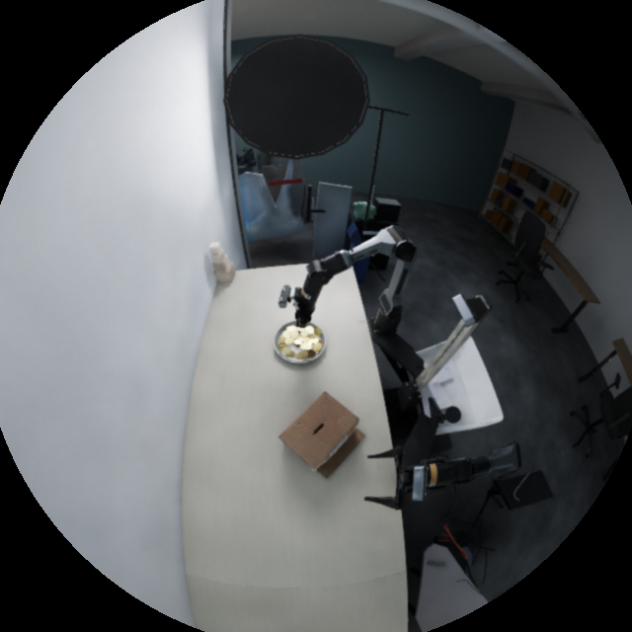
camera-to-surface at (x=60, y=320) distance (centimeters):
21
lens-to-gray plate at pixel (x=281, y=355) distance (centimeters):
84
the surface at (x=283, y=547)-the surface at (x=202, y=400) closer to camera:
surface at (x=283, y=547)
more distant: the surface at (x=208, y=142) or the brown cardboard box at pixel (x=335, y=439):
surface at (x=208, y=142)
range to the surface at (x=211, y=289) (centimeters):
102
